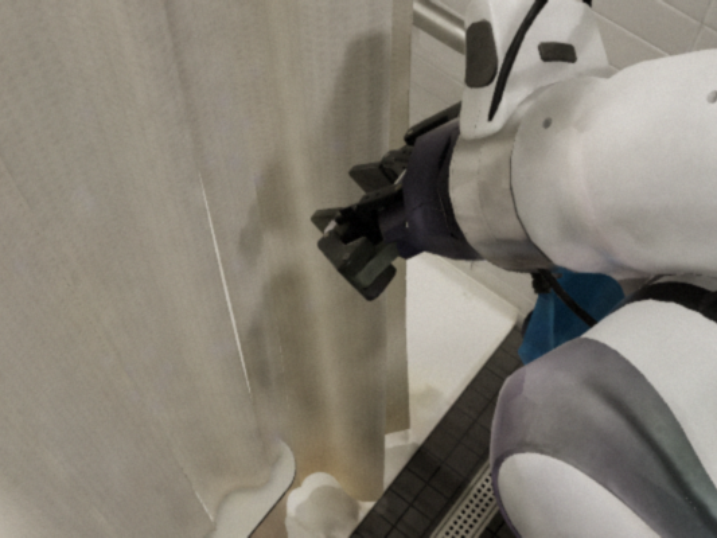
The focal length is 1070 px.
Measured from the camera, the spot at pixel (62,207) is 28.4 inches away.
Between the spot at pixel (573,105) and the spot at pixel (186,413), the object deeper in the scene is the spot at pixel (186,413).
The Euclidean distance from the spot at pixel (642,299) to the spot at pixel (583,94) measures 3.5 inches.
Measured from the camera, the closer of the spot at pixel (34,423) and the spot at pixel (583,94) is the spot at pixel (583,94).
